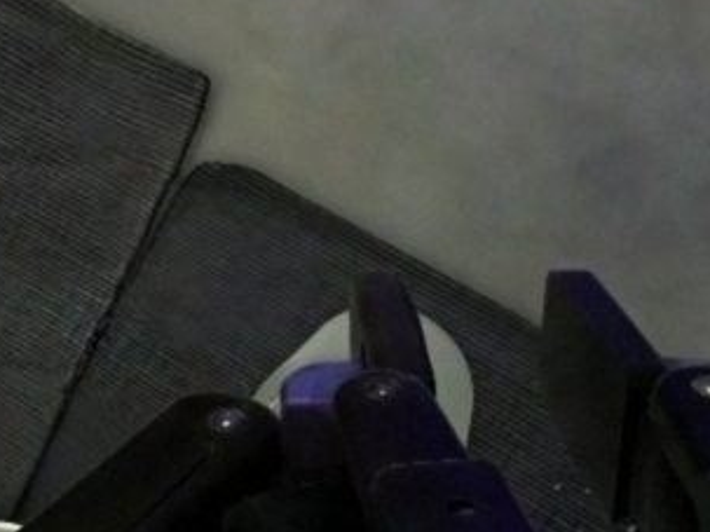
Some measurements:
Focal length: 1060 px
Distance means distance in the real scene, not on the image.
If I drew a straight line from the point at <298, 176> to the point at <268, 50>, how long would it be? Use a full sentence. distance from the point at <298, 176> to the point at <268, 50> is roughly 5.7 centimetres
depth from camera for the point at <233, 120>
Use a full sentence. The camera sees the point at <233, 120> at a depth of 46.6 centimetres.
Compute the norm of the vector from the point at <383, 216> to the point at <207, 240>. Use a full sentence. The distance from the point at <383, 216> to the point at <207, 240> is 8.0 centimetres.
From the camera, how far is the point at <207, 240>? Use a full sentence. The z-distance from the camera to the point at <207, 240> is 47.3 centimetres.
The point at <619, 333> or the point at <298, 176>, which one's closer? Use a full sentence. Depth-wise, of the point at <298, 176> and the point at <619, 333>, the nearer is the point at <619, 333>.
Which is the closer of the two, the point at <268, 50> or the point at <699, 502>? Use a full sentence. In the comparison between the point at <268, 50> and the point at <699, 502>, the closer to the camera is the point at <699, 502>.
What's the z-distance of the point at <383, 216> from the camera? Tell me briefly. The depth at the point at <383, 216> is 46.2 centimetres.
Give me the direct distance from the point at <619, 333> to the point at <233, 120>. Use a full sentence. A straight line from the point at <619, 333> to the point at <233, 120> would be 34.1 centimetres long.
